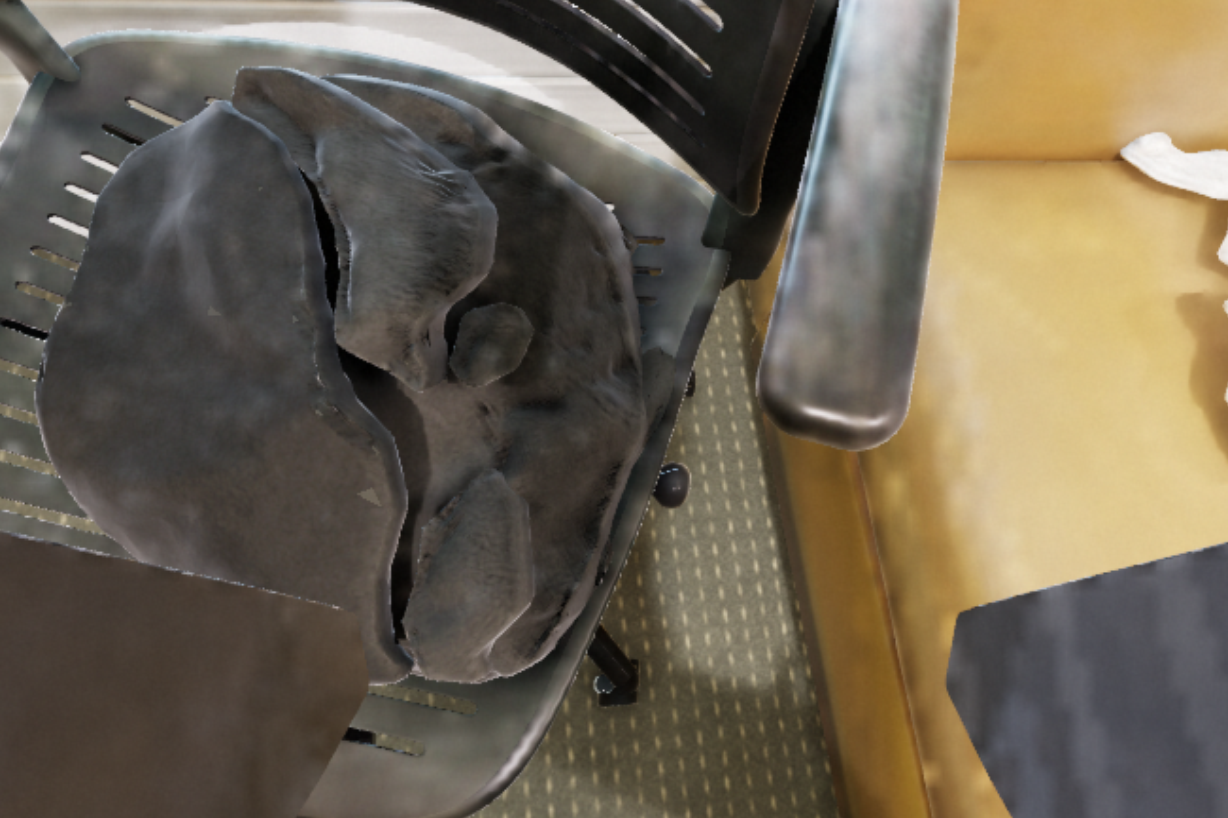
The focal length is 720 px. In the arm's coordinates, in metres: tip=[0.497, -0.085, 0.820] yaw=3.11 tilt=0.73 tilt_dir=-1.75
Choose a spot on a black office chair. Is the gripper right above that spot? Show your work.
Black office chair: pixel (868, 17)
Going straight down, the gripper lands at: (578, 670)
Error right in the picture ≈ 0.094 m
Error up in the picture ≈ 0.243 m
Picture right, in the arm's axes = (cos(yaw), sin(yaw)) = (cos(3.11), sin(3.11)) = (-1.000, 0.032)
Picture up, in the arm's axes = (-sin(yaw), cos(yaw)) = (-0.032, -1.000)
Move = error right * picture right + error up * picture up = 0.094 * (-1.000, 0.032) + 0.243 * (-0.032, -1.000) = (-0.102, -0.240) m
Goal = tip + move = (0.497, -0.085) + (-0.102, -0.240) = (0.395, -0.325) m
Length of the move = sqrt((-0.102)^2 + (-0.240)^2) = 0.261 m
Lined up (within 0.02 m)? 0.261 >= 0.02, so no
